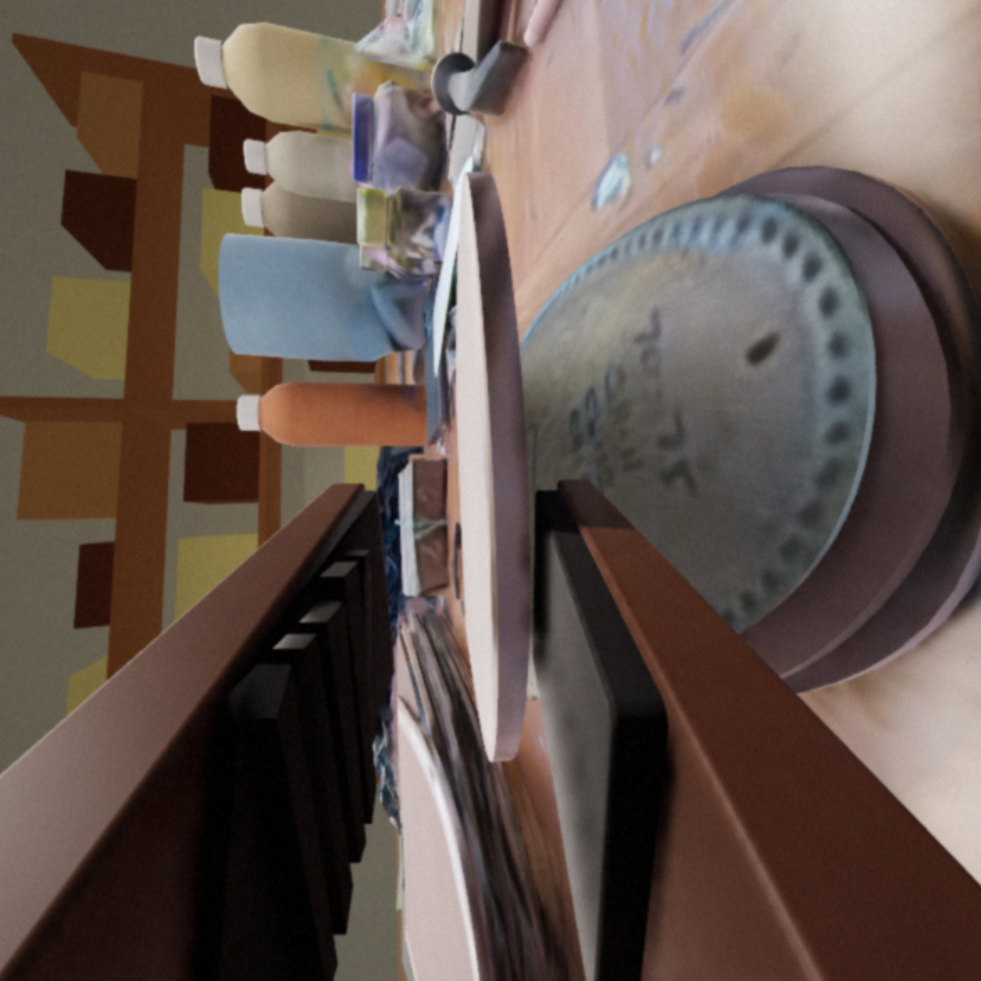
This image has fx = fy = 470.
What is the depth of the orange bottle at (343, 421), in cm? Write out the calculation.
Actual span ≈ 7.4 cm
Edges: (343, 382), (343, 446)
Span in pixels = 446 - 382 = 64 px
Depth = focal length * actual span / span in pixels = 470 * 7.4 / 64 = 54.3 cm
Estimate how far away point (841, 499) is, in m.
0.08
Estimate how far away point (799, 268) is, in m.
0.09
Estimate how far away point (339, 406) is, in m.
0.53
